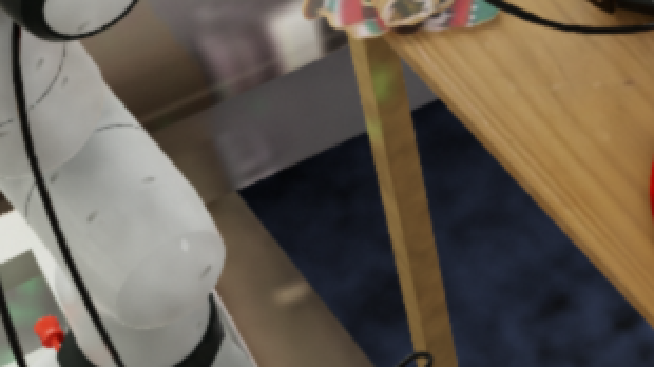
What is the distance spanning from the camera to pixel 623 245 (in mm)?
2046

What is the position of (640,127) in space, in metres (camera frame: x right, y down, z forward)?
(0.251, -0.045, 2.105)

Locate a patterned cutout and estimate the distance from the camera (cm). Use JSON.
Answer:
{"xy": [361, 22], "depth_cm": 219.9}

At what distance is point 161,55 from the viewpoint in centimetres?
292.2

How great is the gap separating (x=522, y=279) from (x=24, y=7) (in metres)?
1.608

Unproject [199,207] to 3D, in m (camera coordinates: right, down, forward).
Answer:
(-0.091, 0.017, 1.891)

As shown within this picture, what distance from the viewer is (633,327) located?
3089 millimetres

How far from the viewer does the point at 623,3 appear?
216.2 cm

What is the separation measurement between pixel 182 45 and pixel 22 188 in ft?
3.365

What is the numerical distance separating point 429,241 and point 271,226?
58.5 centimetres

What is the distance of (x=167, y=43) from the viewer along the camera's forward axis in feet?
9.591

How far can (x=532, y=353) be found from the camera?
10.134ft

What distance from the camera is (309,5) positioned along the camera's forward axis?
87.28 inches

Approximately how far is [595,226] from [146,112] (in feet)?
3.226

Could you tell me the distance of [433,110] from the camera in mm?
3302
